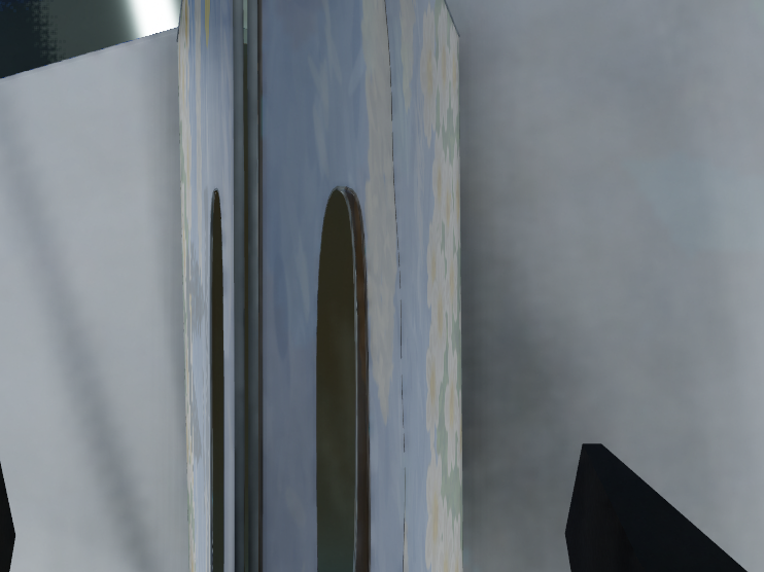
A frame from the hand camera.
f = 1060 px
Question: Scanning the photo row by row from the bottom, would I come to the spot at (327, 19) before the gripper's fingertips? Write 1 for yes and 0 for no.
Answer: 0

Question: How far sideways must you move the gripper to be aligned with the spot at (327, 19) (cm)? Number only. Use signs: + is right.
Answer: 0.3

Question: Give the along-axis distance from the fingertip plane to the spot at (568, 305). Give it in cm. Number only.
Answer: 12.3

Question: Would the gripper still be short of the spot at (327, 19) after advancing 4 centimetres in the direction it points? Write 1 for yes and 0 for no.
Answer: 0

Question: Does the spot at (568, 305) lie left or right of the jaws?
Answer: right

